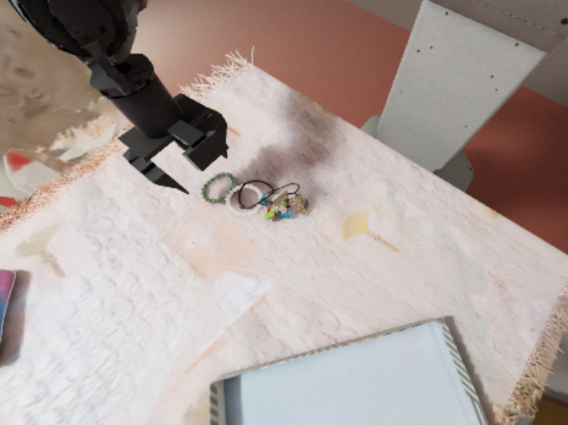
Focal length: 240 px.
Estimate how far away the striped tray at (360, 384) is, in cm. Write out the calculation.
Real size ≈ 35.3 cm
Edges: (210, 417), (486, 417)
Apparent size = 486 - 210 = 276 px
Distance = focal length × real size / apparent size = 240 × 35.3 / 276 = 30.7 cm
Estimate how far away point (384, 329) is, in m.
0.36
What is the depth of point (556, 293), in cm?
38.5
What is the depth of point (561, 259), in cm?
40.5
